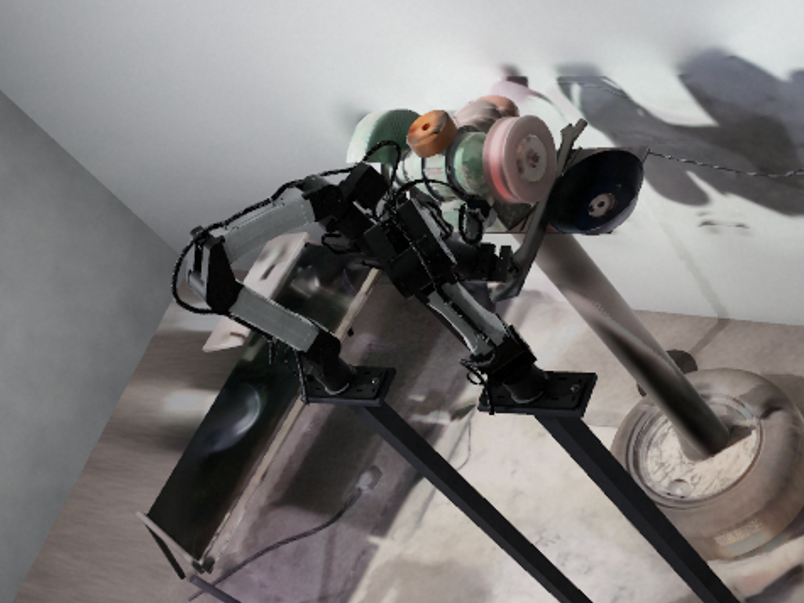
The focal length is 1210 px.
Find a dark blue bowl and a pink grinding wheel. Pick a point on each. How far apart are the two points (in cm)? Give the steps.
Dark blue bowl: pixel (598, 182), depth ~ 225.4 cm
Pink grinding wheel: pixel (510, 149), depth ~ 215.3 cm
Difference in the image plane ~ 18.2 cm
Depth difference = 225.4 - 215.3 = 10.1 cm
Total distance = sqrt(difference in the image plane**2 + depth difference**2) = sqrt(18.2**2 + 10.1**2) = 20.8 cm
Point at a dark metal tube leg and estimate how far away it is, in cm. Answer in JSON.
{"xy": [224, 597], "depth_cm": 343.2}
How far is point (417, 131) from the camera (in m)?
2.267
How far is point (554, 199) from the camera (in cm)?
225.1
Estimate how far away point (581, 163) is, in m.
2.252
